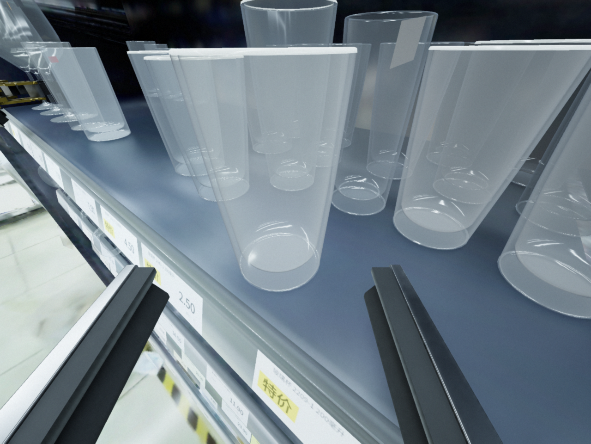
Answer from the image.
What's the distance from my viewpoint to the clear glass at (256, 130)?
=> 8.7 cm
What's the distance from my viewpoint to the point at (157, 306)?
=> 10.0 cm
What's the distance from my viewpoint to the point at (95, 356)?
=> 6.9 cm
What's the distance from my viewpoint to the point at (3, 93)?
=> 42.7 cm
